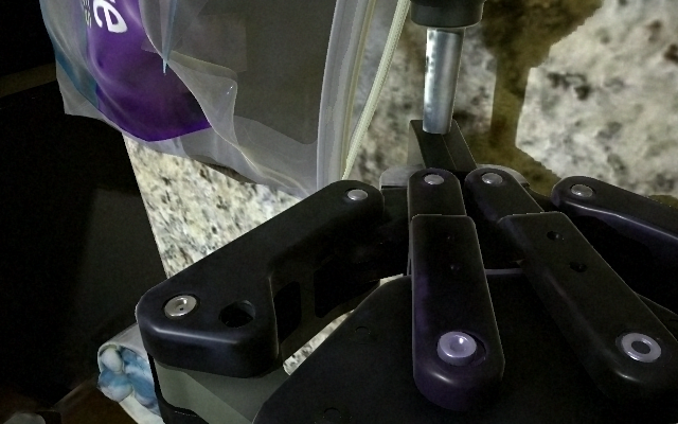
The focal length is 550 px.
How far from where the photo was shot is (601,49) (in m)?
0.15

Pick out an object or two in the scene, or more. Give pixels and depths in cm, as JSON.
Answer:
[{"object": "air blower", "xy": [458, 18], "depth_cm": 13.3}]

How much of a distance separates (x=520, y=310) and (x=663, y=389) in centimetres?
2.5

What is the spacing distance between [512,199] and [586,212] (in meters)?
0.02

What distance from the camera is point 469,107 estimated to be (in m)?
0.18

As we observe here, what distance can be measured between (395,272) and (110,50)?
0.12 m

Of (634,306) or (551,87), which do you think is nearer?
(634,306)

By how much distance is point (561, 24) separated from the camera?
155mm

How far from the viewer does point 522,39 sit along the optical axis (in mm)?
162

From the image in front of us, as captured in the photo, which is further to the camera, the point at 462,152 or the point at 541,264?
the point at 462,152

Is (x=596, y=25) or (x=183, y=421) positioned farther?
(x=596, y=25)

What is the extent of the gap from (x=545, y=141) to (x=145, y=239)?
1.94 m

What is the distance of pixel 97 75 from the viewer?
0.20 m

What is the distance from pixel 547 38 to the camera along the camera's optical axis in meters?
0.16

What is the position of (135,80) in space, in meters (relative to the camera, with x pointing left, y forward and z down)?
(0.072, 0.193, -0.046)

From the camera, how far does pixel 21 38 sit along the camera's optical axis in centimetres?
128.9

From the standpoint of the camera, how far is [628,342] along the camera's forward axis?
77 mm

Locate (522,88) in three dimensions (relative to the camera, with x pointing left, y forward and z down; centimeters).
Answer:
(-5.6, 16.9, -3.8)
